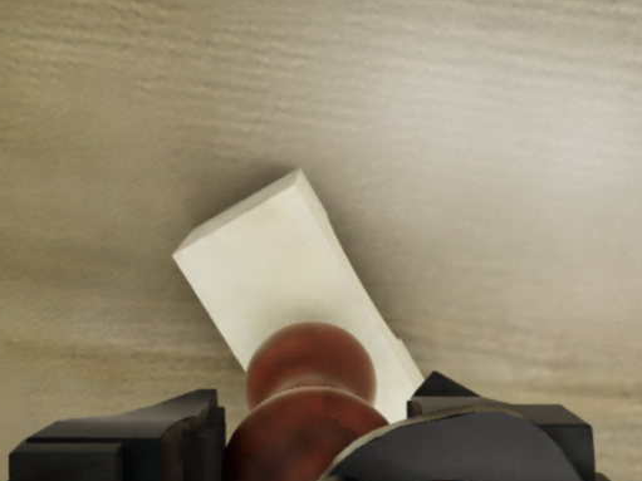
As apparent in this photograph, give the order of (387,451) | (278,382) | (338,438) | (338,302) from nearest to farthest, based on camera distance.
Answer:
(387,451)
(338,438)
(278,382)
(338,302)

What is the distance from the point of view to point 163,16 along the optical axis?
200mm

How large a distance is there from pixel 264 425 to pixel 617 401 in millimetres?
124

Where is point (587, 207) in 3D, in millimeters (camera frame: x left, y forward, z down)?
(-63, 208, -8)

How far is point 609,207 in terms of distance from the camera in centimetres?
20.8

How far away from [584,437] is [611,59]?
132 millimetres

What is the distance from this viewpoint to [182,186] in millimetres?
208

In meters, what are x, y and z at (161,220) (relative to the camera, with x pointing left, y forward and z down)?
(0.038, 0.210, -0.005)

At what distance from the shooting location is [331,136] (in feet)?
0.674

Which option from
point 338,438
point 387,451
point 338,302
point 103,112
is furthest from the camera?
point 103,112

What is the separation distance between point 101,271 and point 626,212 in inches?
4.93

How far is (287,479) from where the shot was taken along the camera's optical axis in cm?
12.1

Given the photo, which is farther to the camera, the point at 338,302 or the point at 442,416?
the point at 338,302

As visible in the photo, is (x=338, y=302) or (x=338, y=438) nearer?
(x=338, y=438)

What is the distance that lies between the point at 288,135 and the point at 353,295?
4.5 cm

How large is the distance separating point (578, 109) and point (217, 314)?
3.72 inches

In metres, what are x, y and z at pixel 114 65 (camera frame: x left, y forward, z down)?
(0.047, 0.203, -0.039)

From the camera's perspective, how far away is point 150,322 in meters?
0.215

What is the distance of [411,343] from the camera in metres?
0.215

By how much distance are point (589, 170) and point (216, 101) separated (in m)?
0.088

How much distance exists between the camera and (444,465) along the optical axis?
0.274ft

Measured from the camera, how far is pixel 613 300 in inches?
8.36

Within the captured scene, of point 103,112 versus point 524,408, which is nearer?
point 524,408
